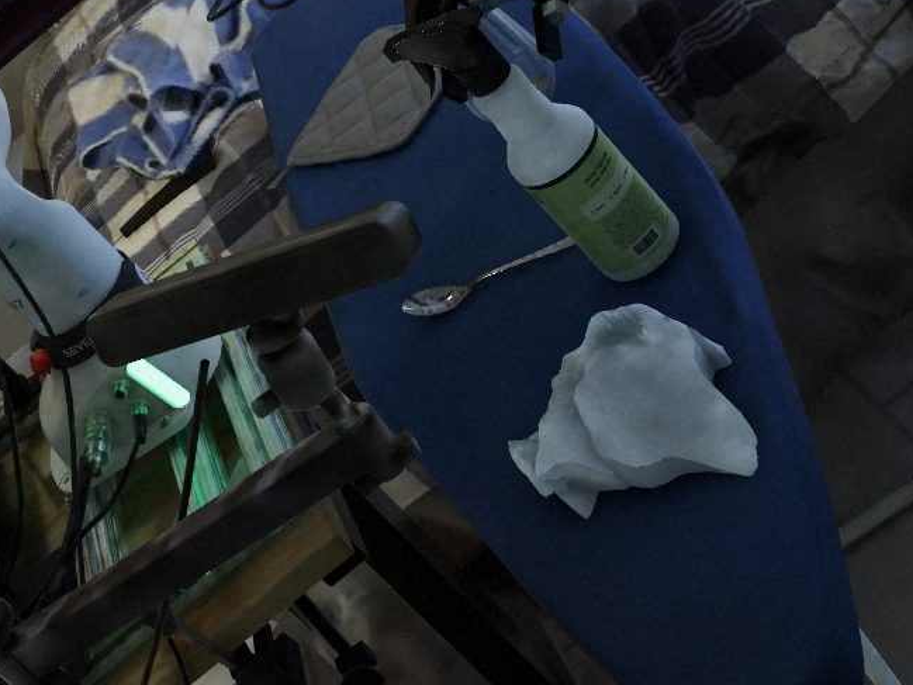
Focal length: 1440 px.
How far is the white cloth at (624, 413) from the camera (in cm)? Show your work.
Physical span: about 11.6 cm
Edge pixels: (598, 313), (644, 487)
Span in pixels = sqrt((644 - 598)^2 + (487 - 313)^2) = 180 px
Distance from the camera = focal length * physical span / span in pixels = 1440 * 11.6 / 180 = 92.8 cm
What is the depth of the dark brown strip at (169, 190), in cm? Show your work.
Physical span: about 17.9 cm
Edge pixels: (119, 231), (213, 157)
Span in pixels = sqrt((213 - 119)^2 + (231 - 157)^2) = 120 px
Distance from the camera = focal length * physical span / span in pixels = 1440 * 17.9 / 120 = 214.8 cm
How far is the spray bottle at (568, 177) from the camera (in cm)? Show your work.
Physical span: about 6.6 cm
Edge pixels: (539, 203), (611, 142)
Span in pixels = sqrt((611 - 539)^2 + (203 - 142)^2) = 94 px
Distance from the camera = focal length * physical span / span in pixels = 1440 * 6.6 / 94 = 101.1 cm
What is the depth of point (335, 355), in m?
1.88
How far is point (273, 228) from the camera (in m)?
1.93
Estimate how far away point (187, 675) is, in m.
1.25
